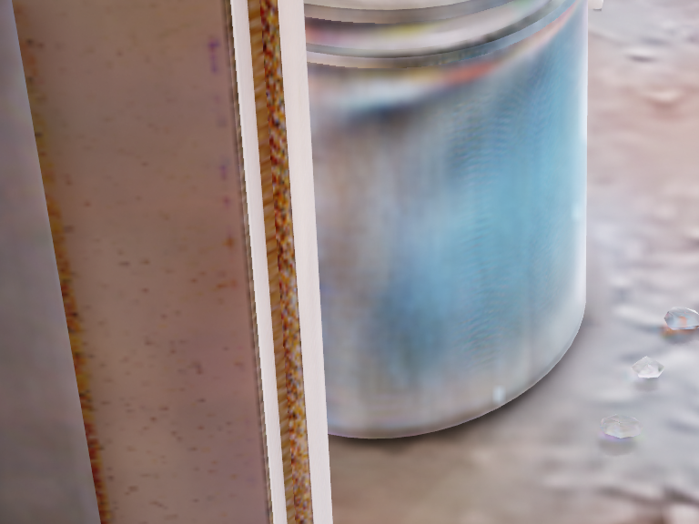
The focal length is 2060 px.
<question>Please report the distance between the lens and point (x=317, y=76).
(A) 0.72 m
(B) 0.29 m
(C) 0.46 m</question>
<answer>(A) 0.72 m</answer>
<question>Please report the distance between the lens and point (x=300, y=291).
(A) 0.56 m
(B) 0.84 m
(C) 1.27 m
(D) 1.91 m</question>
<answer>(A) 0.56 m</answer>
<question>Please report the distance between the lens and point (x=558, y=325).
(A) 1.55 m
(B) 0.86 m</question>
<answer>(B) 0.86 m</answer>
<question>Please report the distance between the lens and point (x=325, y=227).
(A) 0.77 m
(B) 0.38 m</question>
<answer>(A) 0.77 m</answer>
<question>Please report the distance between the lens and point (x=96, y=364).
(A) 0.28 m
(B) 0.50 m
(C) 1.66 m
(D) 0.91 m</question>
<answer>(B) 0.50 m</answer>
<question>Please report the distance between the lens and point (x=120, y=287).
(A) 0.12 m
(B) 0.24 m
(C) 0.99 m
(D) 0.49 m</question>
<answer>(D) 0.49 m</answer>
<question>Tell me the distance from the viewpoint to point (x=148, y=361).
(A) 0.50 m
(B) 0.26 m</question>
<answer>(A) 0.50 m</answer>
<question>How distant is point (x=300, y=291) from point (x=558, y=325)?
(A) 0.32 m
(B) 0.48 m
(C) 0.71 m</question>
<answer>(A) 0.32 m</answer>
